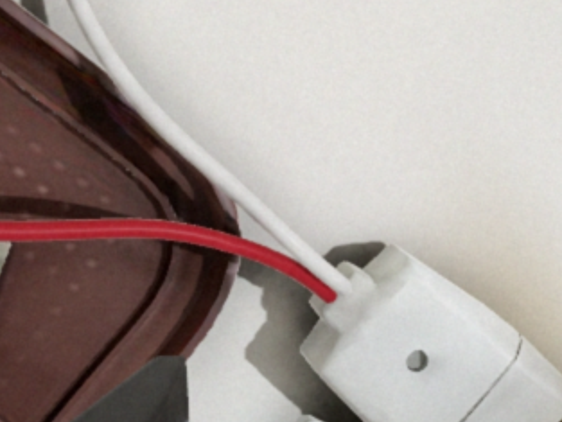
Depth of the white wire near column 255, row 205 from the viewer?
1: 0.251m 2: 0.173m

1

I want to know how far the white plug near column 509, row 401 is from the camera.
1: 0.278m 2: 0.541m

1

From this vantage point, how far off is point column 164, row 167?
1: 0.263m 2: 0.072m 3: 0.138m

1

